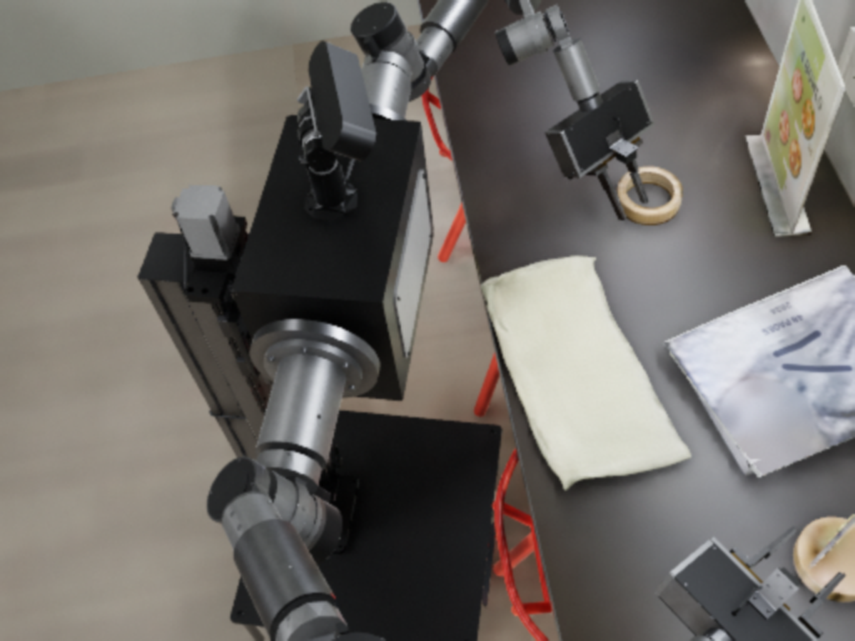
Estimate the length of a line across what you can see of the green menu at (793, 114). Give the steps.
Physical span ≈ 32.9 cm
Edges: (769, 221), (817, 15)
Apparent span = √((817 - 769)² + (221 - 15)²) = 212 px
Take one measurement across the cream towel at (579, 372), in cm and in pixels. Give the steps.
Physical span ≈ 18.2 cm
Edges: (521, 401), (631, 348)
Apparent span = √((631 - 521)² + (401 - 348)²) = 122 px
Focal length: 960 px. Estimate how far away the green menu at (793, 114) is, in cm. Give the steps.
Distance from the camera = focal length · physical span / apparent span = 960 · 32.9 / 212 = 149.0 cm
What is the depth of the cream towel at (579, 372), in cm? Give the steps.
Distance from the camera = focal length · physical span / apparent span = 960 · 18.2 / 122 = 143.2 cm
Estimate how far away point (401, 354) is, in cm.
123.7
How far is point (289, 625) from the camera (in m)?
0.817
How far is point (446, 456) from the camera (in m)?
2.106
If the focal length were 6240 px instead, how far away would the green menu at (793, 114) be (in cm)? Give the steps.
Distance from the camera = focal length · physical span / apparent span = 6240 · 32.9 / 212 = 968.4 cm
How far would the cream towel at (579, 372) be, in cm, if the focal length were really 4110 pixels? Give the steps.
Distance from the camera = focal length · physical span / apparent span = 4110 · 18.2 / 122 = 613.1 cm
